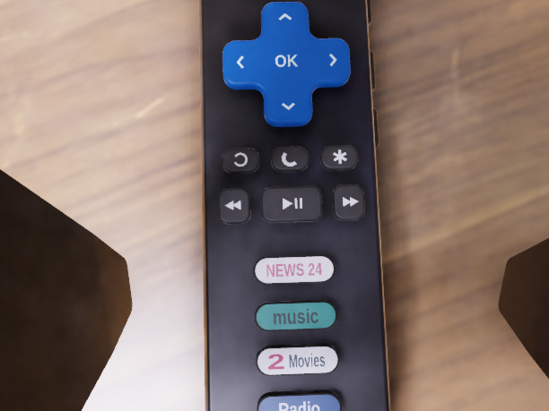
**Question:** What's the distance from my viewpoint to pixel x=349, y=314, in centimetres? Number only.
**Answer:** 11.1

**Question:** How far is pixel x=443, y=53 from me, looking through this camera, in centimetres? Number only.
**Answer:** 13.9

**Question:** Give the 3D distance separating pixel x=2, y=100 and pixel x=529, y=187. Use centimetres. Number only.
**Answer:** 14.4

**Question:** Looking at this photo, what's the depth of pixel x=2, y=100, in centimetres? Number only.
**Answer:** 13.6

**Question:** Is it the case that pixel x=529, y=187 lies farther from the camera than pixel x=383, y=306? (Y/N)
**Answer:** Y

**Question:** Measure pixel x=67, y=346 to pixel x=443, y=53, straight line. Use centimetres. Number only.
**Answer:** 11.9

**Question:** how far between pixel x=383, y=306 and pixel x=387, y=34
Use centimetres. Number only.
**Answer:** 7.6

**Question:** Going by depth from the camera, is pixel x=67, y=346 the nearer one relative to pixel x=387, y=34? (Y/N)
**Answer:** Y

